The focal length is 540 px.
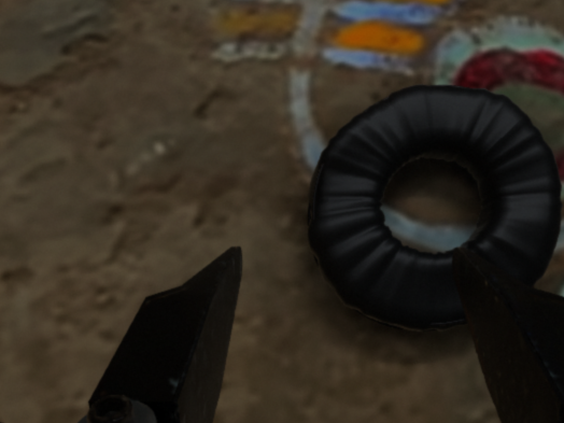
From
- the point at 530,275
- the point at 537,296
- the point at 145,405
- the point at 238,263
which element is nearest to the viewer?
the point at 145,405

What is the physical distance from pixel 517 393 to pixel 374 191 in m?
0.09

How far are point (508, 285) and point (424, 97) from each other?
0.304 feet

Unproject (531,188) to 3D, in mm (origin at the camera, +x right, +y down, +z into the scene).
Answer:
(80, -7, 167)

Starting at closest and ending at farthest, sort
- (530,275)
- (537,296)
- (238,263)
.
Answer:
1. (537,296)
2. (238,263)
3. (530,275)

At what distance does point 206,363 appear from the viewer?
9.2 cm

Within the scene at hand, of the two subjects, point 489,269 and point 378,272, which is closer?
point 489,269

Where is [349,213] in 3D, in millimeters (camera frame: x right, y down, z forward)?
(21, 1, 170)

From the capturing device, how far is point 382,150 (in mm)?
173

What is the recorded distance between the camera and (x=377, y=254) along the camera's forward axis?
16.6 cm

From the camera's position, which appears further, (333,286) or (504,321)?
(333,286)

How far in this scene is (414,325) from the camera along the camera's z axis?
0.537 feet

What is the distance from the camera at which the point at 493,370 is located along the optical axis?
0.321 ft

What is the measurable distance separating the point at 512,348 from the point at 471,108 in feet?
0.35

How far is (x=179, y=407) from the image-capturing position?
0.244 ft

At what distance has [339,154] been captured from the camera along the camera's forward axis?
0.17m

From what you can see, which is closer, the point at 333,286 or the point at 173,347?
the point at 173,347

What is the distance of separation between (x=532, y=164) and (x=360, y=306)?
0.07 meters

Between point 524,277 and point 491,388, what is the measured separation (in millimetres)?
73

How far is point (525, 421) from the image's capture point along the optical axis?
0.269 ft

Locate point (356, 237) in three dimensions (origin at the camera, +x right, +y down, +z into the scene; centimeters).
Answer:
(2.3, 0.8, 16.8)

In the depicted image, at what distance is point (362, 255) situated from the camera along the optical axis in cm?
16.6
